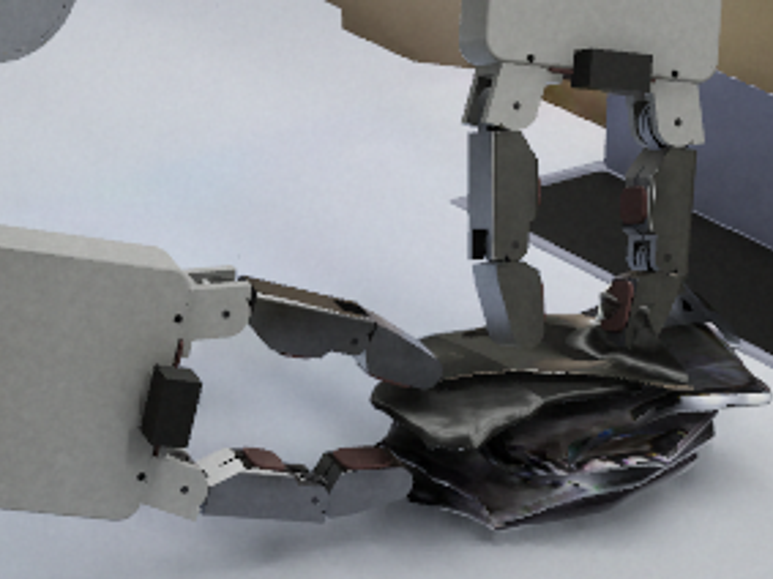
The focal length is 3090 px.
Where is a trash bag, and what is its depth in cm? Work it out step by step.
Pixel: (462, 402)
Endpoints: (385, 413), (655, 334)
Apparent size = √((655 − 385)² + (413 − 334)²) = 281 px
Physical size ≈ 17.0 cm
Depth = focal length × physical size ÷ apparent size = 3090 × 17.0 ÷ 281 = 186.9 cm
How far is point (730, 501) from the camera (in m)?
1.86
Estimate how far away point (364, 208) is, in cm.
232.6
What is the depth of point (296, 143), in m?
2.46
